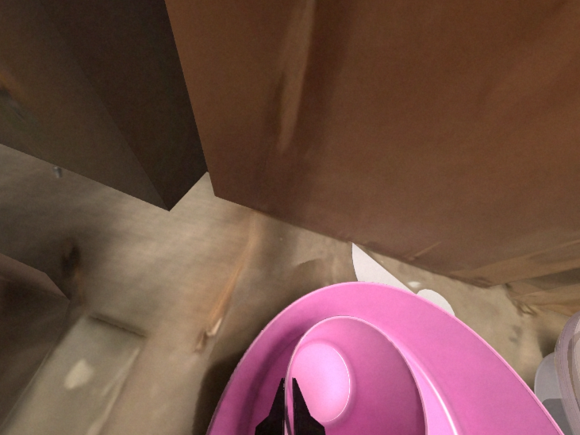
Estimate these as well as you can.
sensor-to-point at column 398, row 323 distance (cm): 21
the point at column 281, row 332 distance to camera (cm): 19
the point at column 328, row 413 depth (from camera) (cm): 15
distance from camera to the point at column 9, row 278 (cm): 15
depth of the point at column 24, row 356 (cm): 15
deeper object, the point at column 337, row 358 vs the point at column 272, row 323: point at column 337, row 358
